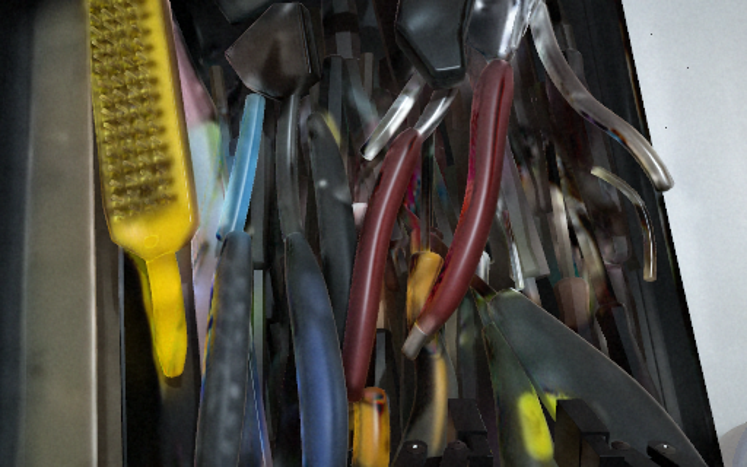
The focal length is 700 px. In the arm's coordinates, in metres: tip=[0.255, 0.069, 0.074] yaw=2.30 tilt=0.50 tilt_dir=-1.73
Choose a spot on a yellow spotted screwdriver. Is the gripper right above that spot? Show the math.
Yellow spotted screwdriver: pixel (527, 415)
Where the gripper would land: (535, 421)
Gap right in the image ≈ -0.003 m
Gap up in the image ≈ 0.003 m
Image right, in the arm's axes = (cos(yaw), sin(yaw)) = (cos(2.30), sin(2.30)) = (-0.666, 0.746)
Image up, in the arm's axes = (-sin(yaw), cos(yaw)) = (-0.746, -0.666)
Move = gap right × image right + gap up × image up = -0.003 × (-0.666, 0.746) + 0.003 × (-0.746, -0.666) = (0.000, -0.004) m
Target = tip + move = (0.255, 0.069) + (0.000, -0.004) = (0.255, 0.065) m
Distance to move = √(0.000² + (-0.004)²) = 0.004 m
Lined up (within 0.02 m)? 0.004 < 0.02, so yes
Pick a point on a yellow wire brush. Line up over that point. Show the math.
Yellow wire brush: pixel (139, 162)
Where the gripper would land: (535, 421)
Gap right in the image ≈ -0.176 m
Gap up in the image ≈ 0.115 m
Image right, in the arm's axes = (cos(yaw), sin(yaw)) = (cos(2.30), sin(2.30)) = (-0.666, 0.746)
Image up, in the arm's axes = (-sin(yaw), cos(yaw)) = (-0.746, -0.666)
Move = gap right × image right + gap up × image up = -0.176 × (-0.666, 0.746) + 0.115 × (-0.746, -0.666) = (0.031, -0.208) m
Target = tip + move = (0.255, 0.069) + (0.031, -0.208) = (0.286, -0.139) m
Distance to move = √(0.031² + (-0.208)²) = 0.210 m
Already lined up (within 0.02 m)? 0.210 ≥ 0.02, so no
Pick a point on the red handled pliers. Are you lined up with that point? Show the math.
Red handled pliers: pixel (496, 85)
Where the gripper would land: (535, 421)
Gap right in the image ≈ -0.010 m
Gap up in the image ≈ 0.132 m
Image right, in the arm's axes = (cos(yaw), sin(yaw)) = (cos(2.30), sin(2.30)) = (-0.666, 0.746)
Image up, in the arm's axes = (-sin(yaw), cos(yaw)) = (-0.746, -0.666)
Move = gap right × image right + gap up × image up = -0.010 × (-0.666, 0.746) + 0.132 × (-0.746, -0.666) = (-0.092, -0.095) m
Target = tip + move = (0.255, 0.069) + (-0.092, -0.095) = (0.163, -0.026) m
Distance to move = √((-0.092)² + (-0.095)²) = 0.132 m
Lined up (within 0.02 m)? 0.132 ≥ 0.02, so no
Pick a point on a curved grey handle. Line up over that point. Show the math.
Curved grey handle: pixel (552, 57)
Where the gripper would land: (535, 421)
Gap right in the image ≈ 0.013 m
Gap up in the image ≈ 0.145 m
Image right, in the arm's axes = (cos(yaw), sin(yaw)) = (cos(2.30), sin(2.30)) = (-0.666, 0.746)
Image up, in the arm's axes = (-sin(yaw), cos(yaw)) = (-0.746, -0.666)
Move = gap right × image right + gap up × image up = 0.013 × (-0.666, 0.746) + 0.145 × (-0.746, -0.666) = (-0.117, -0.087) m
Target = tip + move = (0.255, 0.069) + (-0.117, -0.087) = (0.138, -0.018) m
Distance to move = √((-0.117)² + (-0.087)²) = 0.146 m
Already lined up (within 0.02 m)? 0.146 ≥ 0.02, so no
